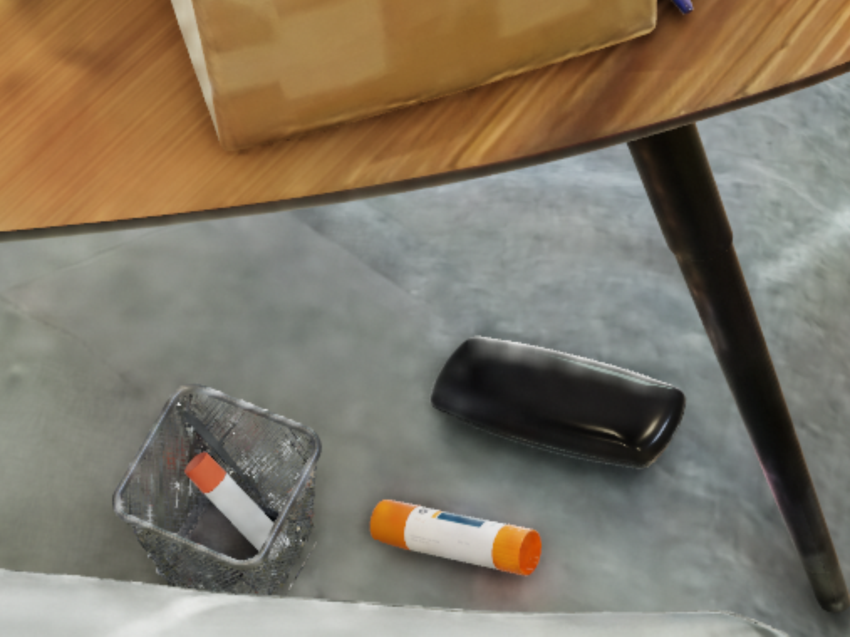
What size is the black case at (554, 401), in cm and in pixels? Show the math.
Real span ≈ 15.9 cm
Endpoints: (439, 373), (677, 432)
Span in the image = √((677 − 439)² + (432 − 373)²) = 245 px
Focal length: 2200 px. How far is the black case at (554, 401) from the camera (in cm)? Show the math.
Depth = focal length × real span ÷ span in the image = 2200 × 15.9 ÷ 245 = 142.8 cm
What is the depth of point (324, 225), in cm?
150.5
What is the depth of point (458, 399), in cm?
137.2
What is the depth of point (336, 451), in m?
1.374
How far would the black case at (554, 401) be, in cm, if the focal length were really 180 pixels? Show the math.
Depth = focal length × real span ÷ span in the image = 180 × 15.9 ÷ 245 = 11.7 cm
